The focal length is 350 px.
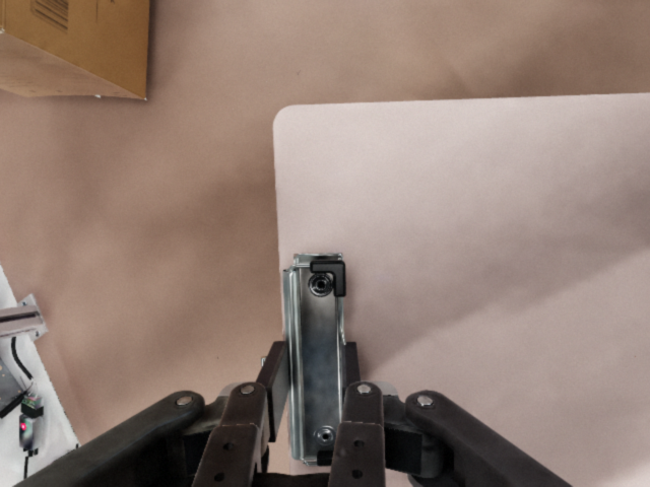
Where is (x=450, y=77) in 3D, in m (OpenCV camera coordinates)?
(0.170, -0.225, 0.473)

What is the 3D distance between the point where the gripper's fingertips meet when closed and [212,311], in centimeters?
42.6

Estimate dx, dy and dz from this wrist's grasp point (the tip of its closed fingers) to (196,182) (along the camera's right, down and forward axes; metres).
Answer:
(-0.199, -0.151, 0.400)

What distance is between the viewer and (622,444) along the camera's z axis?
0.522 ft

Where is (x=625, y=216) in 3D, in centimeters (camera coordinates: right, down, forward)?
(12.4, -1.1, 14.4)

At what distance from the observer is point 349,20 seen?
1.666 ft

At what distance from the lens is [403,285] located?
15.2 centimetres

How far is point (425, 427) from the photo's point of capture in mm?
98

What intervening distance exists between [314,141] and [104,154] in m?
0.599

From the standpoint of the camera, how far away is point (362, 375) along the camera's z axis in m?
0.159

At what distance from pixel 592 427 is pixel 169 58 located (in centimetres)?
68.3

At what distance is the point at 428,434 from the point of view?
10.0 centimetres

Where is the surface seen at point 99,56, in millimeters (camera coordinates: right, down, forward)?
(-295, -245, 463)

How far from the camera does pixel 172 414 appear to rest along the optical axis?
0.336ft

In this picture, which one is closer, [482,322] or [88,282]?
[482,322]

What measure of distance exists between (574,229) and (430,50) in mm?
426

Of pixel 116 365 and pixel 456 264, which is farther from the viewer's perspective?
pixel 116 365

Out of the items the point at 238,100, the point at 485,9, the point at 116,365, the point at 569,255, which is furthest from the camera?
the point at 116,365

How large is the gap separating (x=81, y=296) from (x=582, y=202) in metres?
0.704

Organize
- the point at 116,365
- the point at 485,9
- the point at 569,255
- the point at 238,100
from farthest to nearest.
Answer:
the point at 116,365, the point at 238,100, the point at 485,9, the point at 569,255

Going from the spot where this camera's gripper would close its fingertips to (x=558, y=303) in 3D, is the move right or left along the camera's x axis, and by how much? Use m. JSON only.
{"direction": "right", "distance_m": 0.104}

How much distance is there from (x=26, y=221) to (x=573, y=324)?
0.808 metres

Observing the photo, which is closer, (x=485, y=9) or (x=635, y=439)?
(x=635, y=439)

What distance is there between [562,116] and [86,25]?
54.3cm

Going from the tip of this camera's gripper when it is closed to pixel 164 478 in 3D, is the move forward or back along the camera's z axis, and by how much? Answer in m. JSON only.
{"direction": "back", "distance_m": 0.051}

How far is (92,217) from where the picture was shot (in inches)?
23.75

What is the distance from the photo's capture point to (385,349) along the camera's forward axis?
157mm
